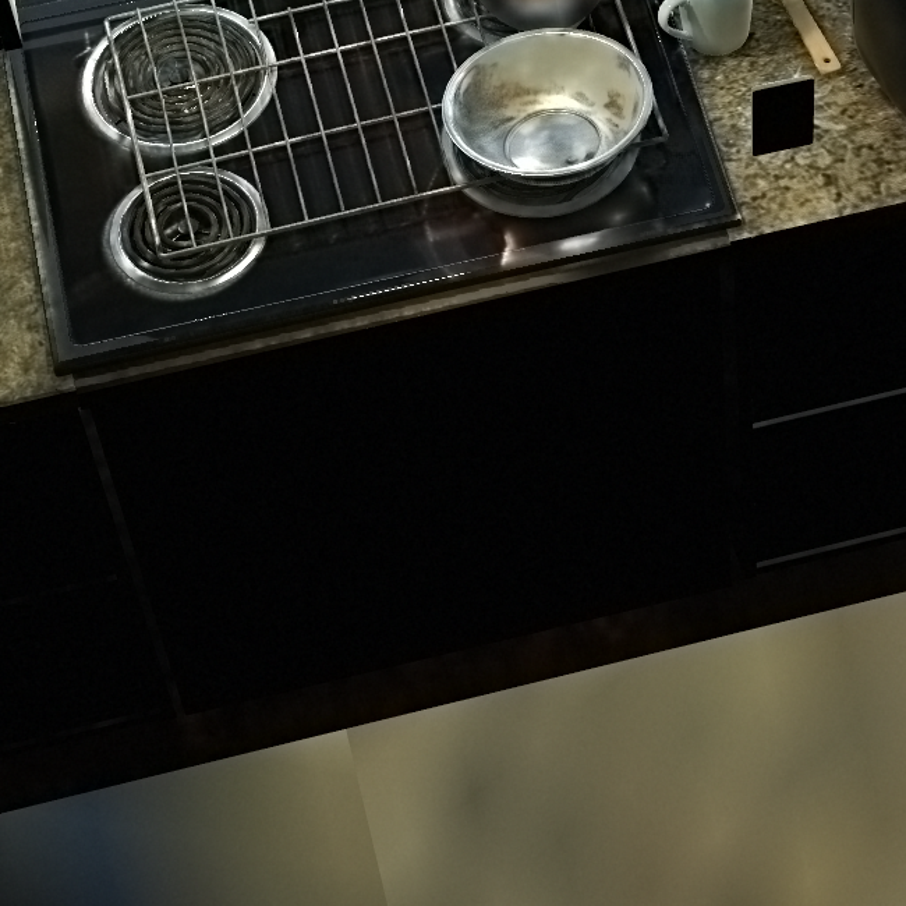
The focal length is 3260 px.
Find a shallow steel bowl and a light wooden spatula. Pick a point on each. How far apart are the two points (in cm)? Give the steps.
Shallow steel bowl: pixel (555, 105), depth ≈ 385.7 cm
Light wooden spatula: pixel (809, 34), depth ≈ 396.0 cm
Offset in the image plane ≈ 31.6 cm
Depth offset = 396.0 - 385.7 = 10.3 cm
Total distance = √(offset in the image plane² + depth offset²) = √(31.6² + 10.3²) = 33.2 cm
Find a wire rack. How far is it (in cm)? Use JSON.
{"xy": [130, 119], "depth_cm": 387.1}
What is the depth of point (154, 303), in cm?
372.5
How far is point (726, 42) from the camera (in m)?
3.927
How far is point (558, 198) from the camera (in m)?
3.845
